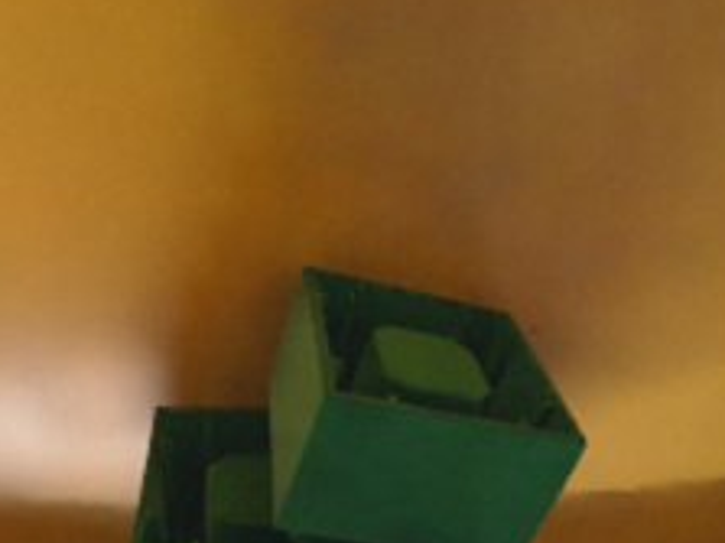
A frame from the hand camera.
The small green toy brick at (349, 427) sits 7.8cm from the camera.
The point at (469, 274) sits 10.9cm from the camera.
The point at (450, 479) sits 8.3cm from the camera.
The point at (642, 17) sits 9.7cm from the camera.
The point at (115, 245) sits 10.0cm from the camera.
